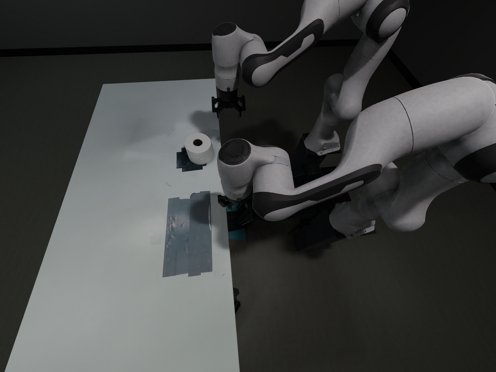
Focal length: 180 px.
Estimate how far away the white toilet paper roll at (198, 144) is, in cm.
90.5
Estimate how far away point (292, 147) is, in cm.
197.2
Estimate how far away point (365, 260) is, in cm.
147.6
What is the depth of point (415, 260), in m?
1.49
